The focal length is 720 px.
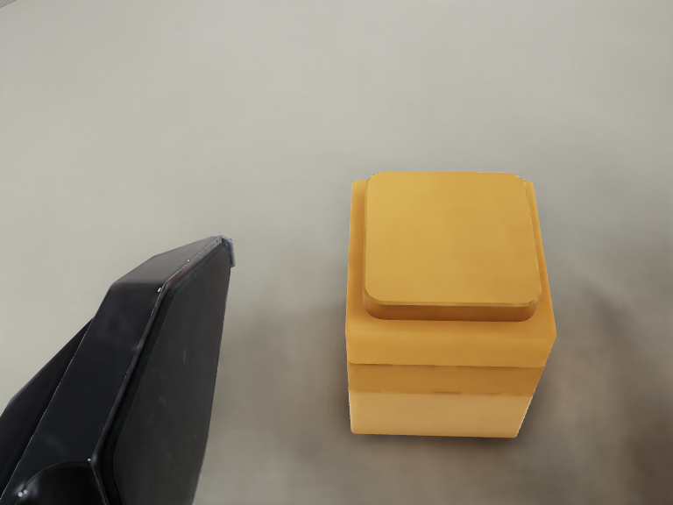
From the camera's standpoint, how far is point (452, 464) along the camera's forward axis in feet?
0.445

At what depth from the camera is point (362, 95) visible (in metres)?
0.198

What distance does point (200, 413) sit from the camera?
0.299 feet

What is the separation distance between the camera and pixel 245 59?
20.9 centimetres

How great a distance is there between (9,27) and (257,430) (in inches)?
6.24

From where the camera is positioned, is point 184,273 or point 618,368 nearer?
point 184,273

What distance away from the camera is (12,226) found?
0.574ft

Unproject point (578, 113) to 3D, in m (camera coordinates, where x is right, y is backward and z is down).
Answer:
(0.064, -0.190, -0.037)

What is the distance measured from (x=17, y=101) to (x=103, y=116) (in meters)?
0.027

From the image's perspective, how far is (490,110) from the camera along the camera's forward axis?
0.192 meters

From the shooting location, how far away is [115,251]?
6.66 inches

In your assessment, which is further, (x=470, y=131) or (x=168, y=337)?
(x=470, y=131)

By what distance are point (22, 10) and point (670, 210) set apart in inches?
7.85

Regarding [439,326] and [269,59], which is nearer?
[439,326]

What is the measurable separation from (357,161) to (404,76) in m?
0.035

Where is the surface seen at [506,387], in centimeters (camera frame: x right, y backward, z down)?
(2.8, -12.0, 2.2)

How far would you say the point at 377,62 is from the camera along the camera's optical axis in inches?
8.10
